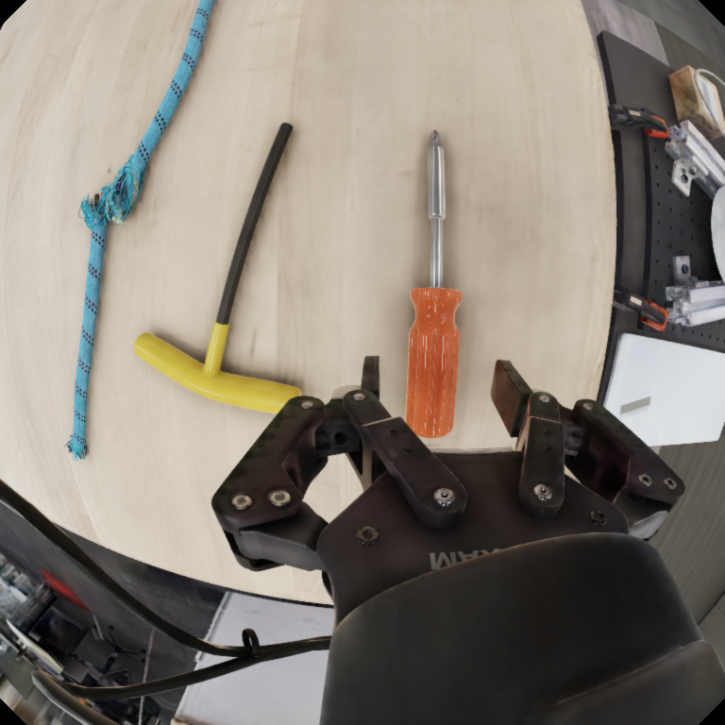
Euclidean distance the orange screwdriver at column 437, row 392 to the blue rope at column 80, row 390	288 mm
true distance the yellow wrench at column 177, row 369 to the surface at column 211, row 36	265 mm
the blue rope at column 80, row 390 range from camera	223 mm
far object the surface at column 286, row 640 vs the orange screwdriver at column 437, row 392	The surface at column 286, row 640
distance camera to the yellow wrench at column 177, row 369	205 mm
viewer distance to the surface at column 391, row 514	76 mm
Distance (the surface at column 507, row 215, the surface at column 311, row 372)	164 mm
depth difference (the surface at column 223, row 579 farther than the surface at column 643, row 472)	203 mm
